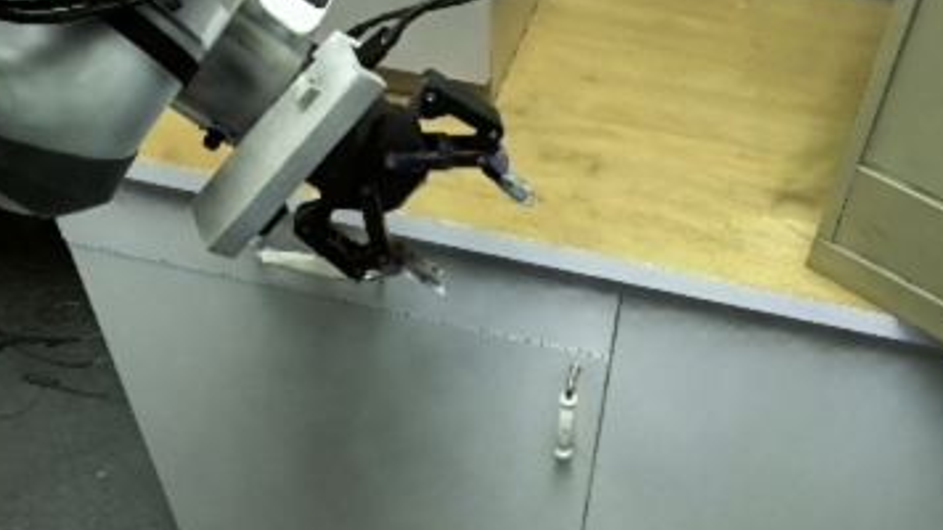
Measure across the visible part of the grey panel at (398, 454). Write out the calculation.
Physical span: about 60.7 cm
Edges: (127, 398), (588, 494)
Span in the image = sqrt((588 - 127)^2 + (494 - 398)^2) = 471 px
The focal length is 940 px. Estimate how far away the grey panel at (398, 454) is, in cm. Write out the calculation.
Depth = focal length * physical span / span in the image = 940 * 60.7 / 471 = 121.1 cm
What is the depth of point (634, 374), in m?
0.986
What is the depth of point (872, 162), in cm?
77.0
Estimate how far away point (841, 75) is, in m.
1.131
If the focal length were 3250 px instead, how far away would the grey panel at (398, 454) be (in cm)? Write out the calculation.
Depth = focal length * physical span / span in the image = 3250 * 60.7 / 471 = 418.8 cm
